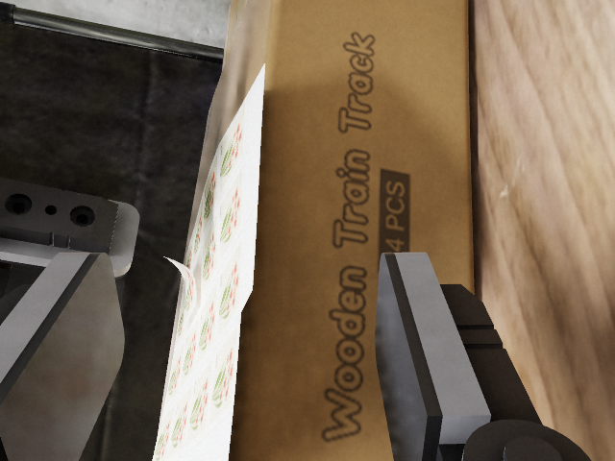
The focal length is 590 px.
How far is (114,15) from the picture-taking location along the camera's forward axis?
3.293ft

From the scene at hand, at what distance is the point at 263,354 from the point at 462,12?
13.4 cm

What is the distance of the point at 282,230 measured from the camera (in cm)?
15.7

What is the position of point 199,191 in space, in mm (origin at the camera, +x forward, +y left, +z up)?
(270, 49, 18)

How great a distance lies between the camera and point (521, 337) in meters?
0.151

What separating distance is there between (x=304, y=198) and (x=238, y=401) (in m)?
0.056

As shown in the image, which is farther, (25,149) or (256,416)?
(25,149)

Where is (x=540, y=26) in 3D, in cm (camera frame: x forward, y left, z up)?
(16.7, -6.6, 5.8)

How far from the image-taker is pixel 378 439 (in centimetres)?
14.8

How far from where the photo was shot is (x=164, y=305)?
71.7 centimetres

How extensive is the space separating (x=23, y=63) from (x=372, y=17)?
0.821 meters

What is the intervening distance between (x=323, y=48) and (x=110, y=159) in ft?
2.278

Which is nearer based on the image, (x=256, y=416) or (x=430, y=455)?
(x=430, y=455)

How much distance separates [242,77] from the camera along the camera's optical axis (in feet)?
0.652

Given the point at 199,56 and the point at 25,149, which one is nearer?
the point at 25,149

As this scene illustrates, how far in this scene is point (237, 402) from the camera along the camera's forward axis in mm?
141

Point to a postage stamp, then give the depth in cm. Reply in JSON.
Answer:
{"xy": [188, 288], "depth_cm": 20.3}

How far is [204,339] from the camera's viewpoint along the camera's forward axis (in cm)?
17.0
